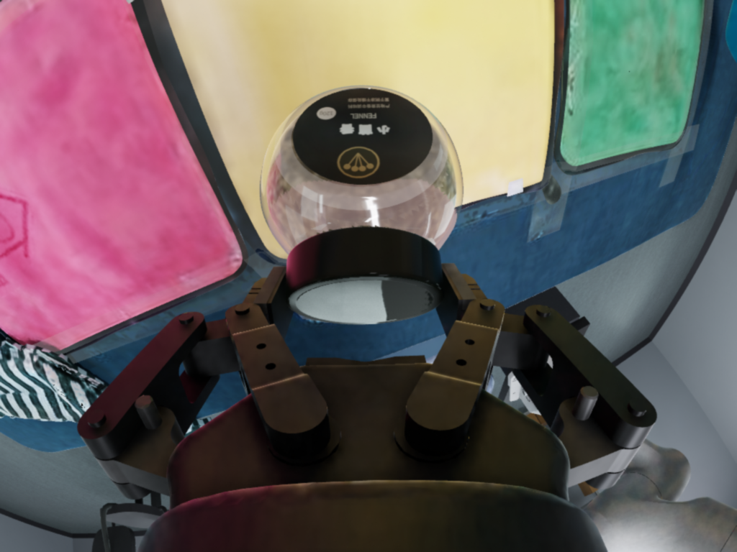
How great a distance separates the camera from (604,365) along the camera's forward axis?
7.9 centimetres

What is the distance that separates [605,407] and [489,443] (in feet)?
0.106

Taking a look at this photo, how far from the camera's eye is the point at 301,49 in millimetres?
187

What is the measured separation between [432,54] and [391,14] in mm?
42

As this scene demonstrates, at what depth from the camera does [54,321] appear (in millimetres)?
246

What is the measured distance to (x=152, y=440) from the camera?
6.8 centimetres

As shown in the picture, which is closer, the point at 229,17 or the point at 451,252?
the point at 229,17

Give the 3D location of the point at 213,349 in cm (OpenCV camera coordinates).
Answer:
(-5.0, 2.4, 10.5)

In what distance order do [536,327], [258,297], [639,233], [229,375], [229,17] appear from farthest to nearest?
[639,233], [229,375], [229,17], [258,297], [536,327]

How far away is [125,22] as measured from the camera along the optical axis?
13.6 centimetres

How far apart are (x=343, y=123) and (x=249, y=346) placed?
0.320ft

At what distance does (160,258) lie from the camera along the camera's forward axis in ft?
0.825

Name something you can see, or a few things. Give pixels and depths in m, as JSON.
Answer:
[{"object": "green mat", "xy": [654, 53], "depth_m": 0.245}]

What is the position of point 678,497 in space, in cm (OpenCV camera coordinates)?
(51.3, 36.7, 35.0)

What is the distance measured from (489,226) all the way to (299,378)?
31.8cm

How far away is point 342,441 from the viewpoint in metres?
0.064

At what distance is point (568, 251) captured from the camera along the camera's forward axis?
0.429 meters

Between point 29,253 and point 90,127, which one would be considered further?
point 29,253
